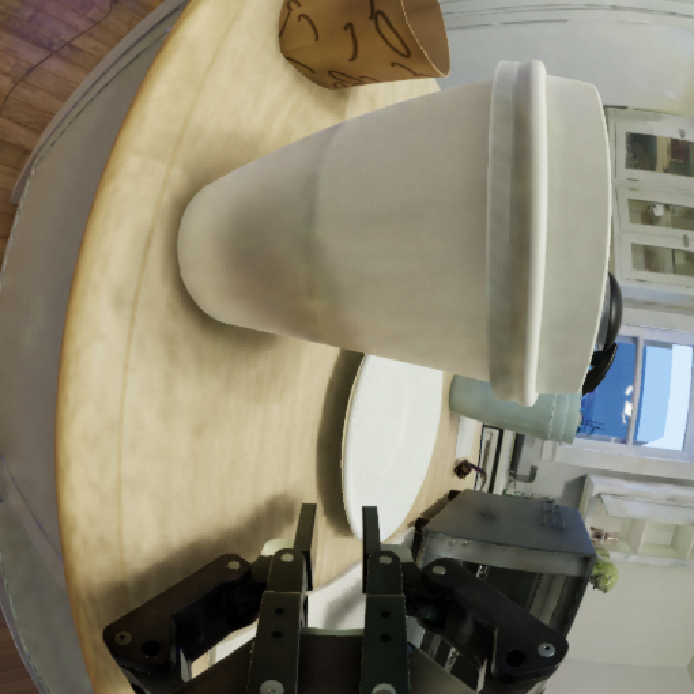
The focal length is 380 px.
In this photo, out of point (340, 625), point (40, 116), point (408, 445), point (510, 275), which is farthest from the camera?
point (40, 116)

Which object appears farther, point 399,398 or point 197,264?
point 399,398

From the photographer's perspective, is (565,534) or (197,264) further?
(565,534)

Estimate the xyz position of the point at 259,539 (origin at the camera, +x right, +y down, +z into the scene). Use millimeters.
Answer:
(-42, 92, 160)

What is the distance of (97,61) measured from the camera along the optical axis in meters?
0.675

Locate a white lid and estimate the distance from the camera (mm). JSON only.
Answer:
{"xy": [564, 192], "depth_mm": 46}

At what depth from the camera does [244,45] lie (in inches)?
4.71

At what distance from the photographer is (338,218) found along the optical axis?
0.238 ft

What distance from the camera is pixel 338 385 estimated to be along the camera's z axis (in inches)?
8.38

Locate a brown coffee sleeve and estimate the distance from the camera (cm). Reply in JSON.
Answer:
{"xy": [347, 29], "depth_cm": 11.9}

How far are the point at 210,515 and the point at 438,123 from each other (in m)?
0.149

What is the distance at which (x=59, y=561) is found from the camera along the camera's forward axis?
163mm

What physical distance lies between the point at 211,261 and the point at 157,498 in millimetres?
82

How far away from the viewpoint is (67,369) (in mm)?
91

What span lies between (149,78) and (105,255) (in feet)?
0.228

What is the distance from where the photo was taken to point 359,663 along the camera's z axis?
0.237 feet

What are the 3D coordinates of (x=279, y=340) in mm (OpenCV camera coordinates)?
(-30, -3, 165)

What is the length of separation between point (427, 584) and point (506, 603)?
28 mm

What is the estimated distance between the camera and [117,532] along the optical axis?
0.320 ft
